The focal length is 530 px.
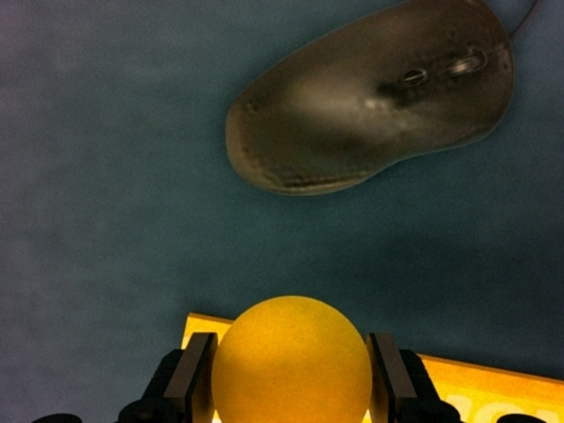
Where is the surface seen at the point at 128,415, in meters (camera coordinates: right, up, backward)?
(-0.032, -0.043, -0.113)

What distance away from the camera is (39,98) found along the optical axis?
224 mm

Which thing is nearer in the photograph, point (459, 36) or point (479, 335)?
point (459, 36)

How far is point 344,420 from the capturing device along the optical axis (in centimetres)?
13.3

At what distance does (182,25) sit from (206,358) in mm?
139

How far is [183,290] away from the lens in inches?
9.48

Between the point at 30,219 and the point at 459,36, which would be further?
the point at 30,219

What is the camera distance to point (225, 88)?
221 mm

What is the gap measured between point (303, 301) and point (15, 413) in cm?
18.7

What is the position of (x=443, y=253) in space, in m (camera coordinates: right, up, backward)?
(0.073, -0.019, -0.234)

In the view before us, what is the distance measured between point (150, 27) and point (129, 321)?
0.425 feet

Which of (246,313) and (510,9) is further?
(510,9)

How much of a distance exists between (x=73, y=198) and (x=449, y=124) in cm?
16.0

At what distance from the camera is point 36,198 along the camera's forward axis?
0.23 meters

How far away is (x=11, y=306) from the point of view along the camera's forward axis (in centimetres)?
24.5

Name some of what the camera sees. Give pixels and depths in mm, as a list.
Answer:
- black cable (530, 17): 206 mm
- computer mouse (326, 96): 186 mm

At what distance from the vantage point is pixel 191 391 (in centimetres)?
12.3

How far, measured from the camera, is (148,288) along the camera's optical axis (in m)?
0.24
